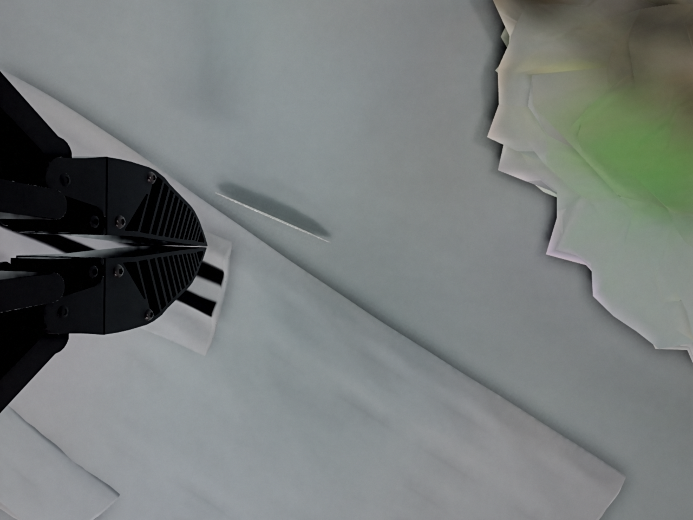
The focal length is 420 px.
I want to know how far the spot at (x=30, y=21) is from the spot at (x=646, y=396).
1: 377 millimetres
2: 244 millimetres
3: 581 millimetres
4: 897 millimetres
1
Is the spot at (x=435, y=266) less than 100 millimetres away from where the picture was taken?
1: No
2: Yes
1
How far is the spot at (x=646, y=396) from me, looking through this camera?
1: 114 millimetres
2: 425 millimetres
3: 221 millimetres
3
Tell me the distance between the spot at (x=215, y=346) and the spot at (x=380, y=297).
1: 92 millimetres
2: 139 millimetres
1
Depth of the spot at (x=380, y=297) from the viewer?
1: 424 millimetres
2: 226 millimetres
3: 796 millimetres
2
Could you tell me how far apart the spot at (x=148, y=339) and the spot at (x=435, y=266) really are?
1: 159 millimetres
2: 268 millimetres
1
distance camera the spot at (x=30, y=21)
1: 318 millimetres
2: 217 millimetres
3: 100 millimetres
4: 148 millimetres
2
